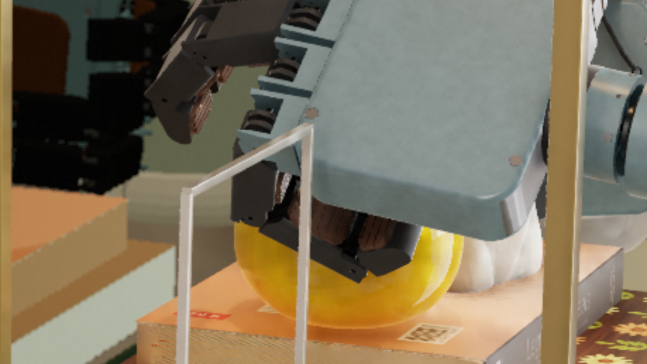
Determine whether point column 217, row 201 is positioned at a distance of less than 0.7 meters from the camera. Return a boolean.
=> false
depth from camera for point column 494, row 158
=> 1.35 meters
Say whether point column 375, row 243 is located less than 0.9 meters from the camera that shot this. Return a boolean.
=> false
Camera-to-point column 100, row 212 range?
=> 1.59 meters
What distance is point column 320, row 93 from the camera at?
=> 1.38 meters
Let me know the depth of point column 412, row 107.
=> 1.37 meters
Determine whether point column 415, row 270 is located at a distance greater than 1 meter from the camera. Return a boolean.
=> true
